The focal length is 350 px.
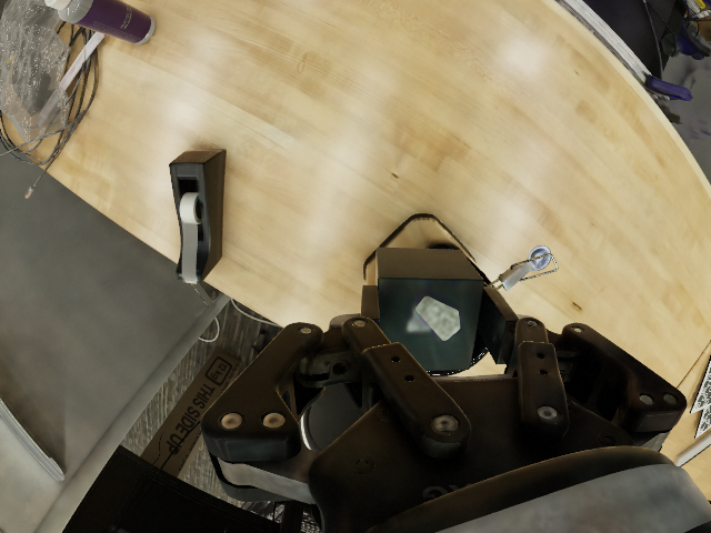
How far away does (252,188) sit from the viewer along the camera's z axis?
0.418 meters

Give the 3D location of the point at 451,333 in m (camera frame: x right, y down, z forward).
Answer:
(0.046, 0.032, 0.163)

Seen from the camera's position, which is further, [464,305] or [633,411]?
[464,305]

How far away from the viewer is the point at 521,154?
39.2 centimetres

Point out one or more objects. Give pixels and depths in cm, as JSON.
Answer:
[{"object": "black tape dispenser", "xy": [194, 258], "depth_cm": 38.7}, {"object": "purple pump bottle", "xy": [99, 11], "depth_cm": 23.6}]

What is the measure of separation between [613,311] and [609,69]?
37.1 cm

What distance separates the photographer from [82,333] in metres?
0.667

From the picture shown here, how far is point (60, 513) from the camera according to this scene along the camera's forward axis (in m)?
0.367

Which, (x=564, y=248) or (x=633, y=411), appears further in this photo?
(x=564, y=248)

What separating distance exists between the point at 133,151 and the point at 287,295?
0.301m

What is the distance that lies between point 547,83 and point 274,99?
344mm

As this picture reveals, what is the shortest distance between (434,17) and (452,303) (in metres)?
0.371

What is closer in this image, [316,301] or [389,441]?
[389,441]

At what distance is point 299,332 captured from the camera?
0.377 ft

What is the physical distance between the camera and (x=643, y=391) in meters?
0.074

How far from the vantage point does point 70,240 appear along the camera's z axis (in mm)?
746

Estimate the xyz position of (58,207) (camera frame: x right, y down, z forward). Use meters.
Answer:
(-0.847, -0.169, 0.738)

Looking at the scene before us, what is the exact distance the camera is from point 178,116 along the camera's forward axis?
15.28 inches
